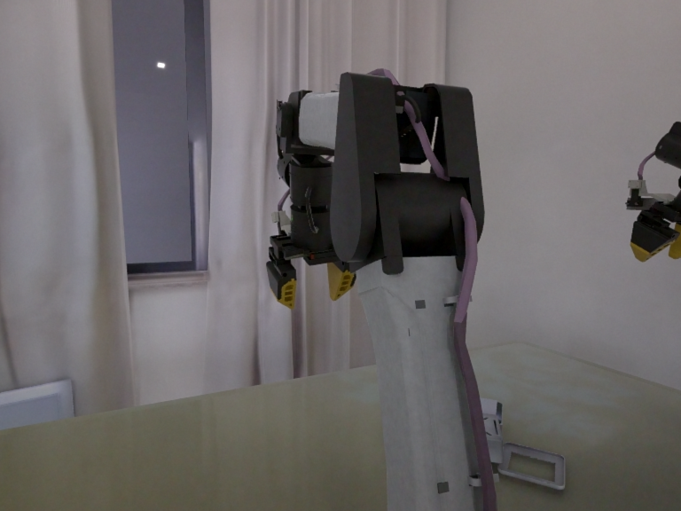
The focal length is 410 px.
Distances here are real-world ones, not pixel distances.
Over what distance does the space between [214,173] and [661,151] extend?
1.301 m

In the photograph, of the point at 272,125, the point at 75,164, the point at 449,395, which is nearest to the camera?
the point at 449,395

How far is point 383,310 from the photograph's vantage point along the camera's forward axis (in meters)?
0.260

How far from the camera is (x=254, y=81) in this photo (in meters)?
1.506

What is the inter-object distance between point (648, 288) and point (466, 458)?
1.243 m

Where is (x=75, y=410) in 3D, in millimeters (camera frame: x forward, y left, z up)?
(1284, 828, -484)

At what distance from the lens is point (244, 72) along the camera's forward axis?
1.497 m

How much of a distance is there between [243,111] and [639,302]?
143.4 cm

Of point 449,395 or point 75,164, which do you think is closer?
point 449,395

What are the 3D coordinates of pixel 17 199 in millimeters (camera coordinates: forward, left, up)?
(1225, 964, 168)

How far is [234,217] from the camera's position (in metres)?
1.528

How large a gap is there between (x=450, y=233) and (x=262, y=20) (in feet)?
4.860

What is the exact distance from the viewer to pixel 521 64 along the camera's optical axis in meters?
1.541

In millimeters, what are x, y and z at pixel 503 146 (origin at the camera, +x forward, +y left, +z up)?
(1633, -647, 432)

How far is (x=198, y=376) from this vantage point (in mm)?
1606

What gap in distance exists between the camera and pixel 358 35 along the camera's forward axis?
1680mm

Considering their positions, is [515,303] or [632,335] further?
[515,303]

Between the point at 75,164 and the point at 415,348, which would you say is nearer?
the point at 415,348

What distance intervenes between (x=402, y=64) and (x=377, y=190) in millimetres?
1693

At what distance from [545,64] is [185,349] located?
168.4cm

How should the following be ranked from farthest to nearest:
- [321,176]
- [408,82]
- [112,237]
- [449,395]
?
[408,82] > [112,237] > [321,176] > [449,395]

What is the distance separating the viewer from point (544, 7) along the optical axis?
144.7 cm

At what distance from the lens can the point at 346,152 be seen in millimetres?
271
